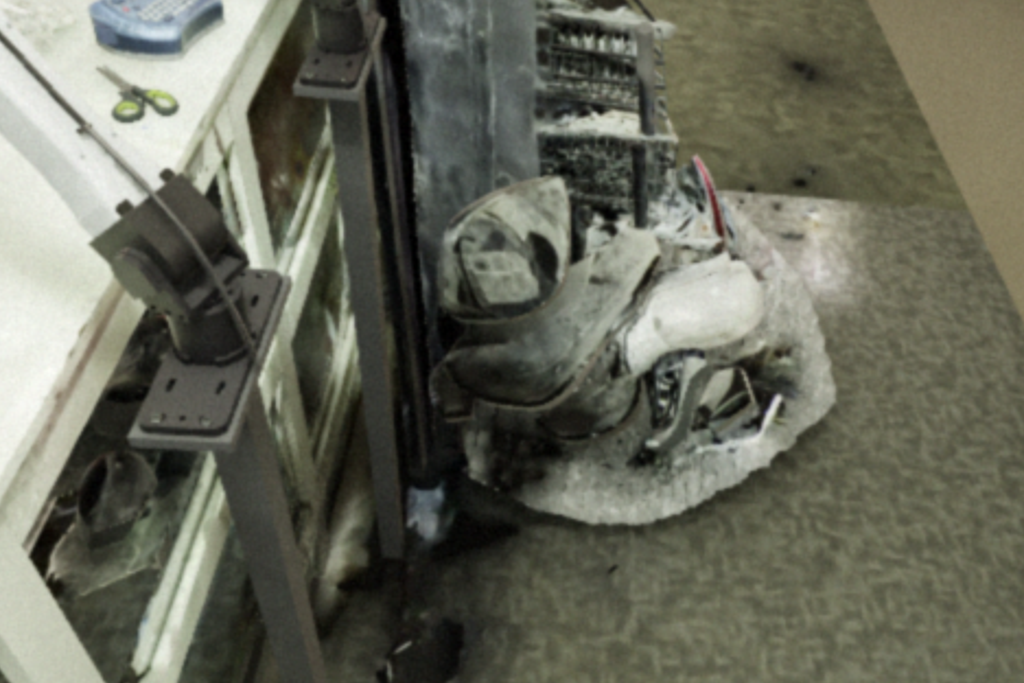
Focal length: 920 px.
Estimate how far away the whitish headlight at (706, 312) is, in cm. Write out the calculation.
Real size ≈ 15.6 cm
Opposite edges: (696, 280), (717, 345)
Apparent size = √((717 − 696)² + (345 − 280)²) = 68 px
Distance from the camera = focal length × real size / apparent size = 920 × 15.6 / 68 = 211.1 cm
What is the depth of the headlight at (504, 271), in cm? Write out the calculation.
Real size ≈ 24.6 cm
Opposite edges: (504, 188), (504, 321)
Apparent size = 321 − 188 = 133 px
Distance from the camera = focal length × real size / apparent size = 920 × 24.6 / 133 = 170.2 cm
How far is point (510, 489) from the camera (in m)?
1.985
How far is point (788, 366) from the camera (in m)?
2.339
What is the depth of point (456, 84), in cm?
157.9
